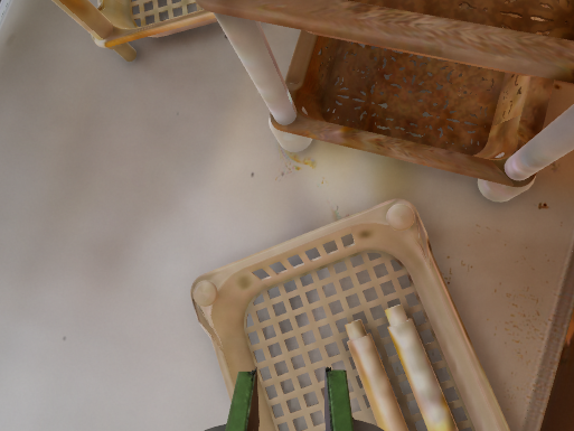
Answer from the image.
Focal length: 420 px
- What's nearer the camera in this picture, the spot at pixel (172, 31) or the cream leg located at (386, 413)? Tell me briefly.
- The cream leg located at (386, 413) sits closer.
- What's the depth to the cream tray located at (229, 309)? Tell me briefly.
- 12.8 inches.
- Is the spot at pixel (419, 45) or is the spot at pixel (472, 429) the farther one from the camera? Tell me briefly.
- The spot at pixel (472, 429) is further.
- hey which is further back, the spot at pixel (266, 10) or the spot at pixel (365, 101)
Tell me briefly.
- The spot at pixel (365, 101) is the more distant one.
- is the camera less than 21 inches away from the spot at pixel (387, 101)
- Yes.
